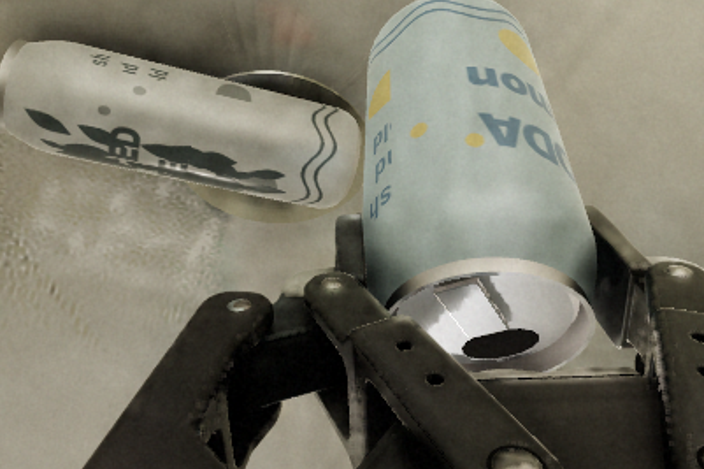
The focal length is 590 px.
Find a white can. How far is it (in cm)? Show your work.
Pixel: (325, 153)
Edges: (165, 177), (187, 70)
Apparent size = √((187 − 165)² + (177 − 70)²) = 109 px
Actual size ≈ 5.0 cm
Depth = focal length × actual size ÷ apparent size = 590 × 5.0 ÷ 109 = 27.1 cm
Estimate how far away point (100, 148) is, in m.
0.25
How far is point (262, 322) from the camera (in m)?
0.11
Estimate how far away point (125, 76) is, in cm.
25.0
